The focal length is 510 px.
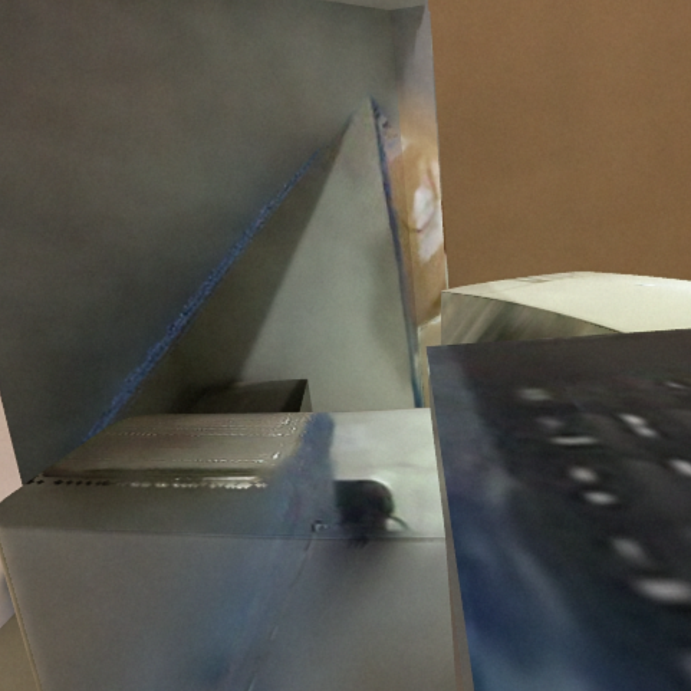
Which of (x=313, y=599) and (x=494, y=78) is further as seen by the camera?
(x=494, y=78)

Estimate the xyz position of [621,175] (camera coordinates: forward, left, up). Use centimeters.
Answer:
(98.8, -55.9, 34.3)

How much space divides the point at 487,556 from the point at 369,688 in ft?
0.93

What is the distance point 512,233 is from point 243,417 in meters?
0.80

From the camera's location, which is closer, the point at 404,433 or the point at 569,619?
the point at 569,619

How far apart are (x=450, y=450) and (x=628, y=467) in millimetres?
33

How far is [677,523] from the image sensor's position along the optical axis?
0.08 m

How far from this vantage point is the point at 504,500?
89 mm

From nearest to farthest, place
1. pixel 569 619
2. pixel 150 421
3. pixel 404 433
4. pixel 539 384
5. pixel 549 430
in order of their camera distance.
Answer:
pixel 569 619 < pixel 549 430 < pixel 539 384 < pixel 404 433 < pixel 150 421

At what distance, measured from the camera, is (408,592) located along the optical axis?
11.38 inches

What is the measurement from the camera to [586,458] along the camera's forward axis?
9.8 centimetres

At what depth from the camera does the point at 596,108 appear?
37.73 inches

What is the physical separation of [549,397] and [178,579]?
0.873ft

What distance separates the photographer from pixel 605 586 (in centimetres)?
6.9

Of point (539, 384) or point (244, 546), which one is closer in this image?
point (539, 384)

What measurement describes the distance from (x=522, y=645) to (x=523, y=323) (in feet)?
1.70

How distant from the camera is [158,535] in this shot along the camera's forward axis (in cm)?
30.6

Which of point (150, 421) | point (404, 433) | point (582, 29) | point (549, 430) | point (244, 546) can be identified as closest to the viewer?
point (549, 430)

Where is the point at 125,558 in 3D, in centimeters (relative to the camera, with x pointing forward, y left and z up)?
(31.3, 12.8, -12.3)

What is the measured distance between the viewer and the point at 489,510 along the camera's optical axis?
8.7cm

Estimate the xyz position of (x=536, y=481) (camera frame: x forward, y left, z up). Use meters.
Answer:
(0.093, -0.035, -0.025)

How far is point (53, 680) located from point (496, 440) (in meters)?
0.37

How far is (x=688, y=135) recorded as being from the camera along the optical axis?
0.95m
